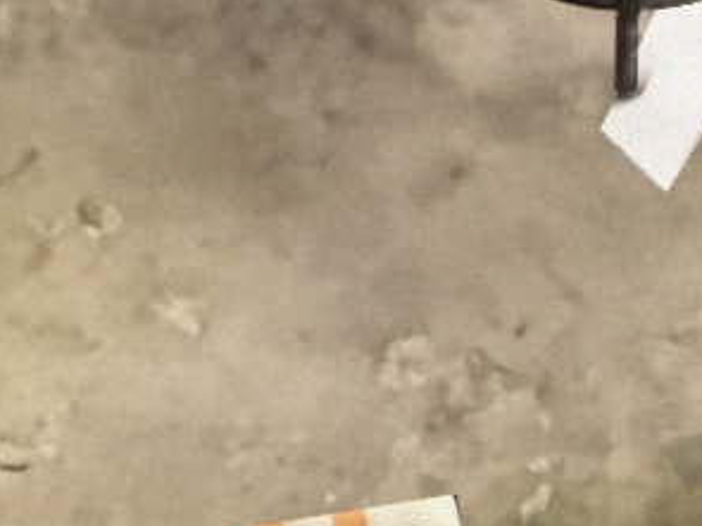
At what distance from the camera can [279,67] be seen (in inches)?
207.23

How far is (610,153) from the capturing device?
5226 mm

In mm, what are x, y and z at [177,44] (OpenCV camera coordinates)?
(-154, -194, 5274)

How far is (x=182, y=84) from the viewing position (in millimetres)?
5257

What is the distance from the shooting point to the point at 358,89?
5254 millimetres

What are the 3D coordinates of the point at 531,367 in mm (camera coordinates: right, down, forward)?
(157, 91, 5139)

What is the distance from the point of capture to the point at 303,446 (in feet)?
16.760

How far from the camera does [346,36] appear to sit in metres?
5.276

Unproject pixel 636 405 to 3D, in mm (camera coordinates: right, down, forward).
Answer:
(247, 124, 5123)

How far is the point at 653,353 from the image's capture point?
5144 millimetres

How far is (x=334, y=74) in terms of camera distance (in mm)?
5260

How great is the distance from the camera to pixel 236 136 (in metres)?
5.235

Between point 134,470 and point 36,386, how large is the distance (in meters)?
0.116
